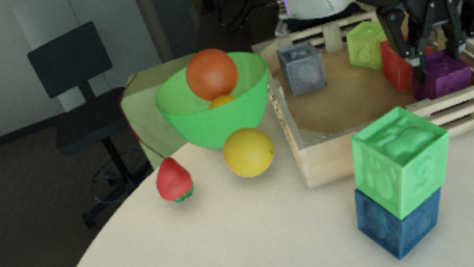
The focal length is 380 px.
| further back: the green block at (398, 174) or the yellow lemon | yellow lemon |
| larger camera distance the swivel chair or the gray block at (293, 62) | swivel chair |
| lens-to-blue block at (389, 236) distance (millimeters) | 292 |
